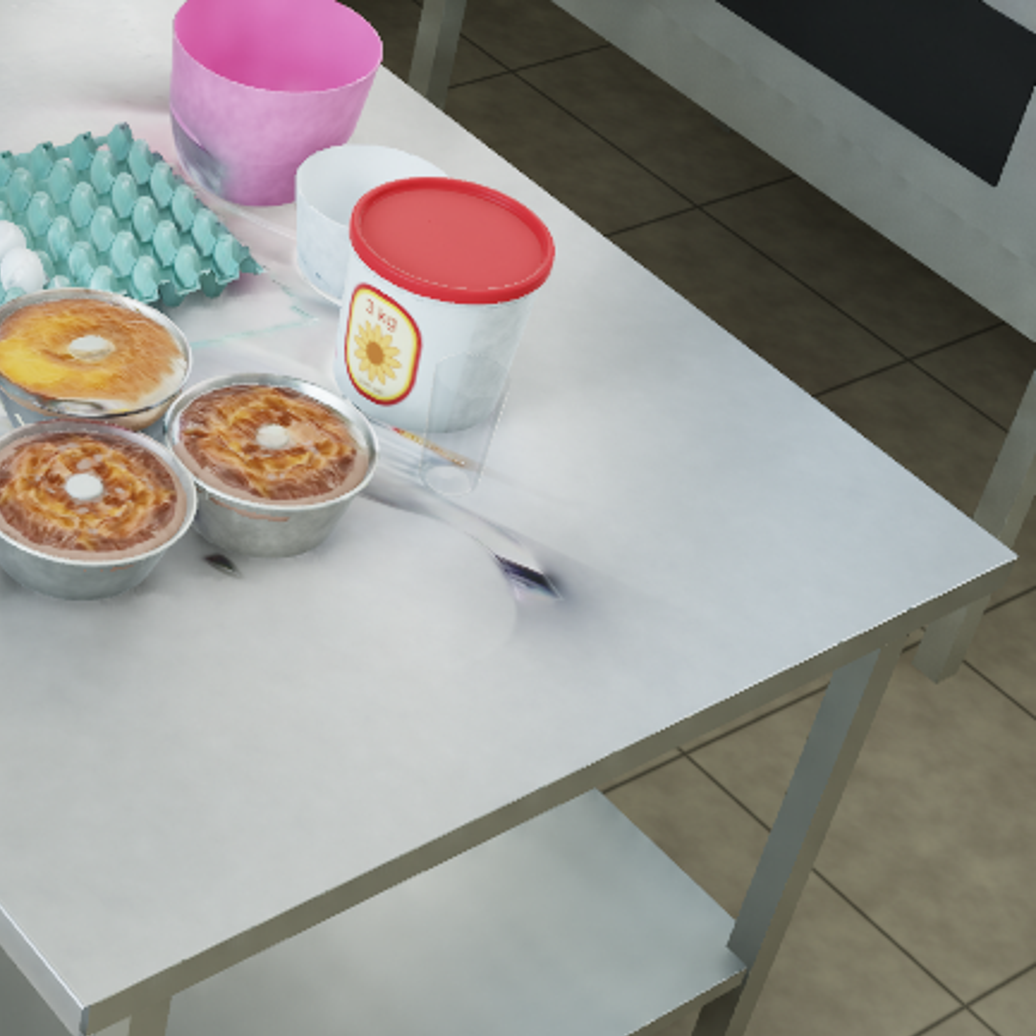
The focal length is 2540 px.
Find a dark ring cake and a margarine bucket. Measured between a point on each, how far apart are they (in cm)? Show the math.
Dark ring cake: at (144, 503), depth ≈ 220.0 cm
Margarine bucket: at (439, 257), depth ≈ 238.3 cm
Gap across the image ≈ 35.7 cm
Depth gap = 238.3 - 220.0 = 18.3 cm
Straight-line distance = sqrt(gap across the image^2 + depth gap^2) = sqrt(35.7^2 + 18.3^2) = 40.1 cm
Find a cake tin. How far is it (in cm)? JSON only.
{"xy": [72, 577], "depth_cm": 216.5}
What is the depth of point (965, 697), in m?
3.566
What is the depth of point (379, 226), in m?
2.409
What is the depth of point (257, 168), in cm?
265.1
